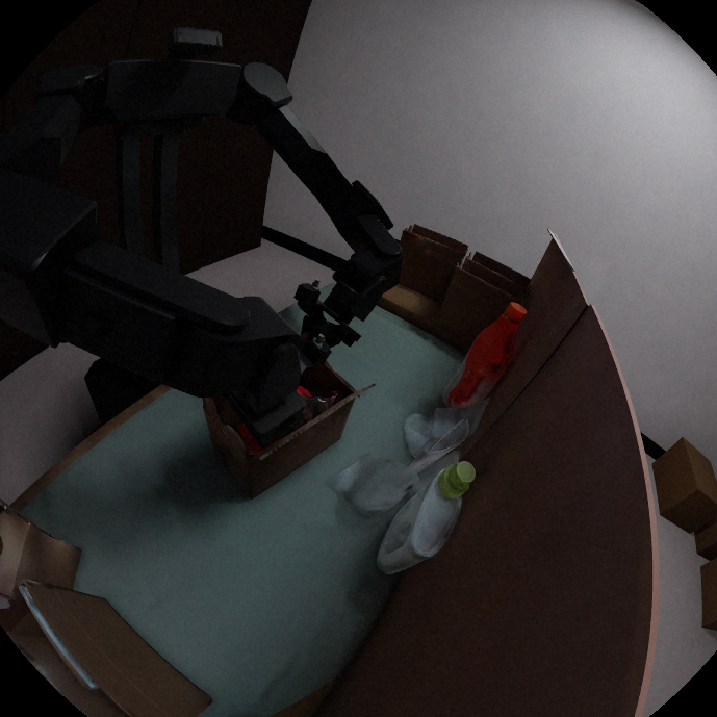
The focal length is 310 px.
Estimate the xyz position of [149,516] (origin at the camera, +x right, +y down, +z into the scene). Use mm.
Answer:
(-340, 252, 378)

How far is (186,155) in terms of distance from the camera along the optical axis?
4.429 feet

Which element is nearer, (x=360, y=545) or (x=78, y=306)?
(x=78, y=306)

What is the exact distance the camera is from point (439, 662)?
0.16 meters

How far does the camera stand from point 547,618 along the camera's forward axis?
0.11m

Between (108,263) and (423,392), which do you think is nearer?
(108,263)

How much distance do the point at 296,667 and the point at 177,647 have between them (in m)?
0.17

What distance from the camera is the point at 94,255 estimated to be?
16.0 cm

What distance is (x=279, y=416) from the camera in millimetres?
324

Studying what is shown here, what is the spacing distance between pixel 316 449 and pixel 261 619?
0.30 m

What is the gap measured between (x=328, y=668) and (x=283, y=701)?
0.284 feet

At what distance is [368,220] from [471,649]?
64.5 cm

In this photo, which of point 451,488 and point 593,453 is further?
point 451,488

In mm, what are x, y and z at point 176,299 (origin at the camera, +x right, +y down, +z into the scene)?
(-124, -40, 184)

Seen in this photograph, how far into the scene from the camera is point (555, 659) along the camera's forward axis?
0.262ft

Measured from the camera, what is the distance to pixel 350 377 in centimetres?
72.7

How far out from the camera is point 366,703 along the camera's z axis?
0.17 m
